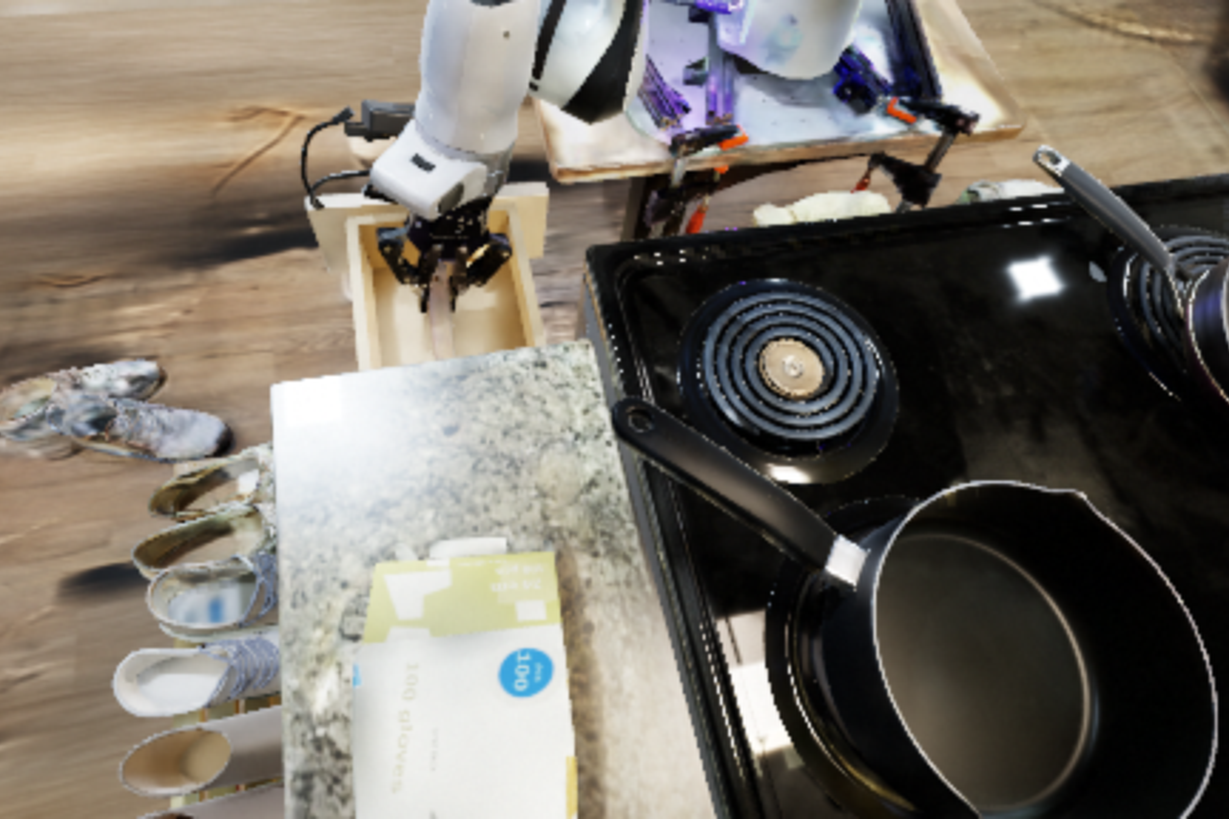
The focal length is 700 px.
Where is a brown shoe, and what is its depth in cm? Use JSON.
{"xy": [217, 740], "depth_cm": 81.3}
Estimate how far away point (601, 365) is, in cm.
62.4
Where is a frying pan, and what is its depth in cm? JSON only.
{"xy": [1133, 228], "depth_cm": 59.3}
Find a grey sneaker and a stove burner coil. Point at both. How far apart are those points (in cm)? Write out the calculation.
Grey sneaker: pixel (100, 436), depth ≈ 134.3 cm
Stove burner coil: pixel (780, 362), depth ≈ 58.1 cm
Difference in the image plane ≈ 111.7 cm
Depth difference = 134.3 - 58.1 = 76.2 cm
Straight-line distance = sqrt(difference in the image plane^2 + depth difference^2) = sqrt(111.7^2 + 76.2^2) = 135.2 cm
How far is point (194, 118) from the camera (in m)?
1.80
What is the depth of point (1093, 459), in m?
0.59
